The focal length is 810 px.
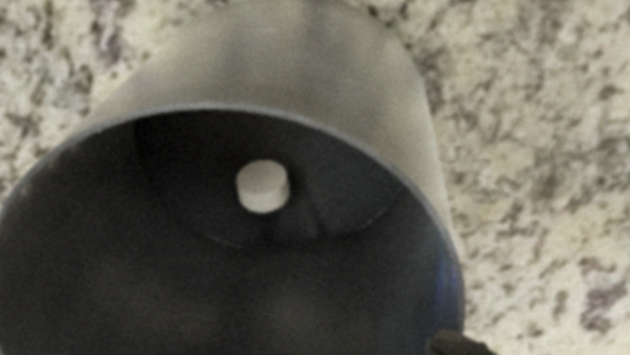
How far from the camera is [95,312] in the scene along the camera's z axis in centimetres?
29.6

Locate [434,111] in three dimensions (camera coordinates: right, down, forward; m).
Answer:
(0.055, -0.030, 0.373)

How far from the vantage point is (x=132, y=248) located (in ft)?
1.12

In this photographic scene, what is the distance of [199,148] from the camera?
0.38 metres

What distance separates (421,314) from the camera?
0.28 meters

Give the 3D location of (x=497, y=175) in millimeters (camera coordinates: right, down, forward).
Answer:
(87, -1, 384)

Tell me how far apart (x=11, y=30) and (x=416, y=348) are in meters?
0.23

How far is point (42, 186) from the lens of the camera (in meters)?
0.25

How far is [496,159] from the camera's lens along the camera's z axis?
0.38 m

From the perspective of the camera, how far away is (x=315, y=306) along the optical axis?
0.34m

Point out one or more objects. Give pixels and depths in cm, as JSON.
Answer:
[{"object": "white bottle cap", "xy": [259, 186], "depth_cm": 36.4}]

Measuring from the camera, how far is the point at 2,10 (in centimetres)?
36.1

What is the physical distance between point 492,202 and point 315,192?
0.09 metres

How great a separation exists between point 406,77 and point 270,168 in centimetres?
8.8
